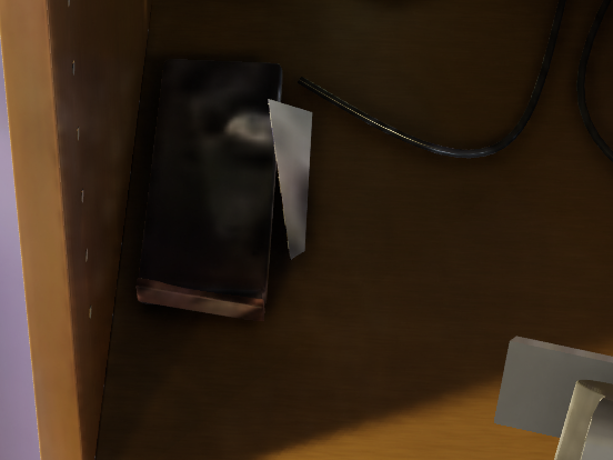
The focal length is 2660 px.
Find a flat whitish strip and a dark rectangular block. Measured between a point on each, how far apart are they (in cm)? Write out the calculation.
Flat whitish strip: pixel (289, 136), depth ≈ 113.0 cm
Dark rectangular block: pixel (198, 111), depth ≈ 113.5 cm
Difference across the image ≈ 4.0 cm
Depth difference = 113.5 − 113.0 = 0.5 cm
Distance = √(difference across the image² + depth difference²) = √(4.0² + 0.5²) = 4.0 cm
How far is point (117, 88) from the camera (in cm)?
105.8
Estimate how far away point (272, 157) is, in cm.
111.6
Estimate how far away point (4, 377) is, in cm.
161.1
